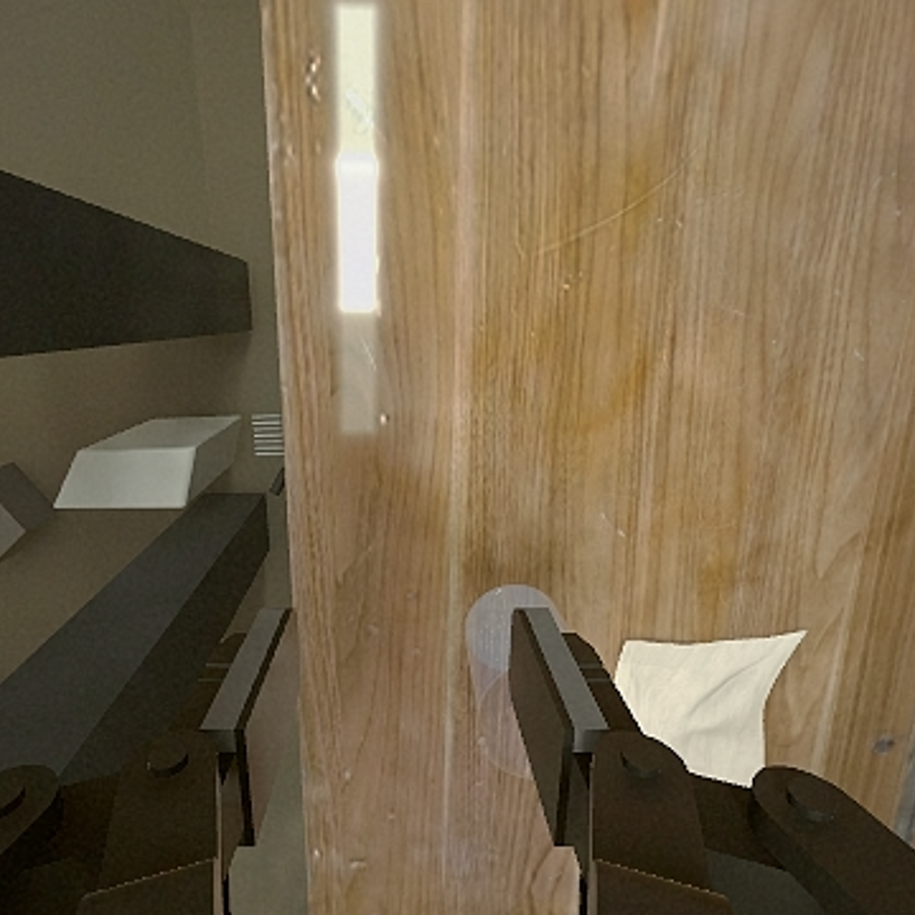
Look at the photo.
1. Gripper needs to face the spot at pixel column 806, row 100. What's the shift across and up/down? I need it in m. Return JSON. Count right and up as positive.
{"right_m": 0.227, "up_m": 0.182}
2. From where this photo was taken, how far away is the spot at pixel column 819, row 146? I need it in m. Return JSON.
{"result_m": 0.320}
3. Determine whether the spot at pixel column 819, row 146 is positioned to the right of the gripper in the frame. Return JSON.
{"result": true}
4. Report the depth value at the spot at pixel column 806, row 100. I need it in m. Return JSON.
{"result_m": 0.314}
